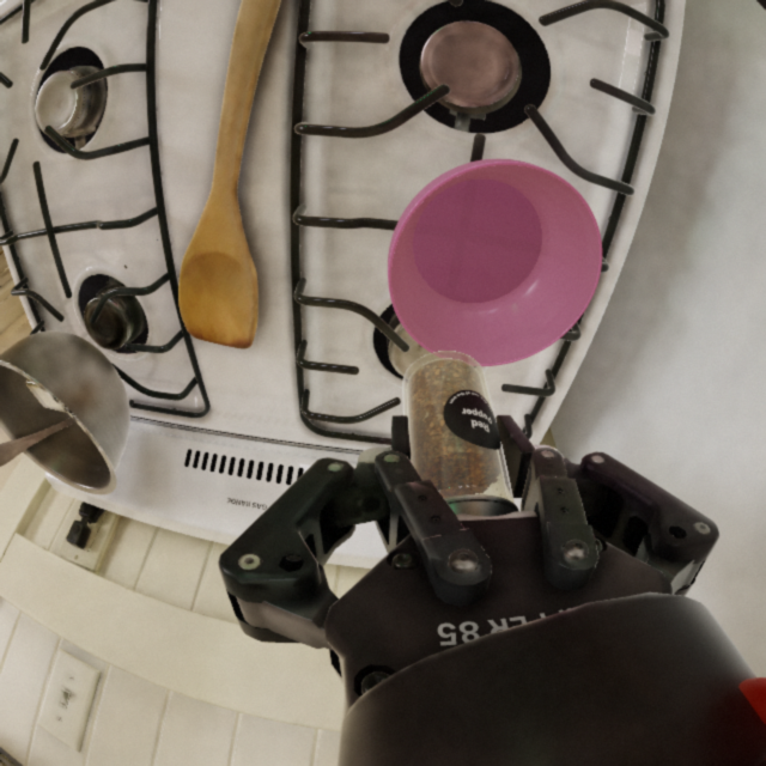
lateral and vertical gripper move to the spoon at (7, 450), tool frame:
0.427 meters left, then 0.069 meters down
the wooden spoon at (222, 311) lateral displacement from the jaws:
0.158 meters left
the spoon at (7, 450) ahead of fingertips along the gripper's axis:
0.056 meters
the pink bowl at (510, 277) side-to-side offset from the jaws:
0.051 meters right
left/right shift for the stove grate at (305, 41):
0.073 meters left
